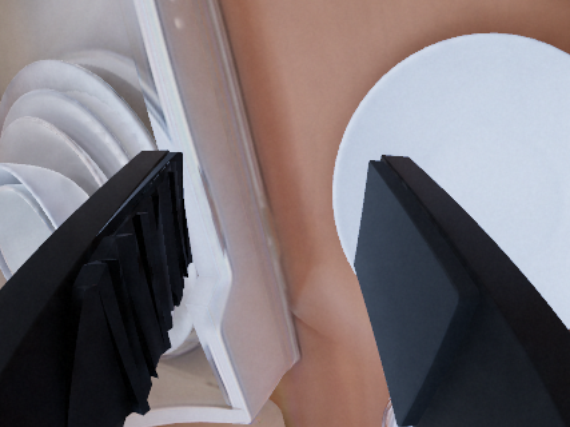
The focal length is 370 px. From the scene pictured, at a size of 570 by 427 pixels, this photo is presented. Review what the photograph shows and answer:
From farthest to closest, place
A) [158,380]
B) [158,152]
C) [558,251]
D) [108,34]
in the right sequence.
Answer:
[158,380] → [108,34] → [558,251] → [158,152]

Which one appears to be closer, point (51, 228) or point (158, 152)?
point (158, 152)

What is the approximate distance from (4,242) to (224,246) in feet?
0.61

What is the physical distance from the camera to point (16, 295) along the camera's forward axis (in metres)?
0.03

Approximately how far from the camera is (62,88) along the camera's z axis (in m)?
0.20

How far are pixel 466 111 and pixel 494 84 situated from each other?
1.9cm

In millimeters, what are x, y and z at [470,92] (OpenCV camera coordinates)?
(83, -54, 146)

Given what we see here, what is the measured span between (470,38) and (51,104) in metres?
0.23

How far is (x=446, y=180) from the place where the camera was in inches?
6.78

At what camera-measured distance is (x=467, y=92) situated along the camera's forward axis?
0.482 ft

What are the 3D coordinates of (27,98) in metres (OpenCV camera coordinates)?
(-0.172, -0.082, 0.201)

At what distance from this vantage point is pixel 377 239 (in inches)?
2.74

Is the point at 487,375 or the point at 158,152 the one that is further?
the point at 158,152

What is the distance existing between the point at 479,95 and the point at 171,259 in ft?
0.48

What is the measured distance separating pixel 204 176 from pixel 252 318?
3.76 inches

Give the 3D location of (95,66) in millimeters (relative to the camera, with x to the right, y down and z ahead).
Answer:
(-128, -105, 221)

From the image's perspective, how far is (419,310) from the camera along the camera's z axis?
4.7cm

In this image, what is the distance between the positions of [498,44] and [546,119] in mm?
41

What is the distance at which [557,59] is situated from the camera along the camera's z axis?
0.12 meters

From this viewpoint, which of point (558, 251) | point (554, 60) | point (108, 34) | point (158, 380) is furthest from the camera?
point (158, 380)

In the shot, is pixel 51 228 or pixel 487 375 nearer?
pixel 487 375

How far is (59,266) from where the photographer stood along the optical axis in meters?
0.04

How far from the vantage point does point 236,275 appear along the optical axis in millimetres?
214
